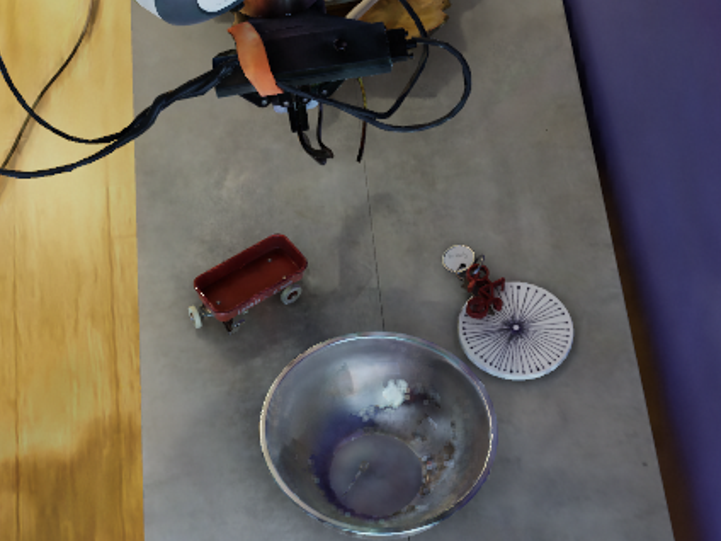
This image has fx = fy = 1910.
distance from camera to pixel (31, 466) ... 2.51 metres.
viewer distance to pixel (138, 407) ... 2.56 metres.
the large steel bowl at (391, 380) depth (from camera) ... 1.66 metres.
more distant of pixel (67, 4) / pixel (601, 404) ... Pixel (67, 4).
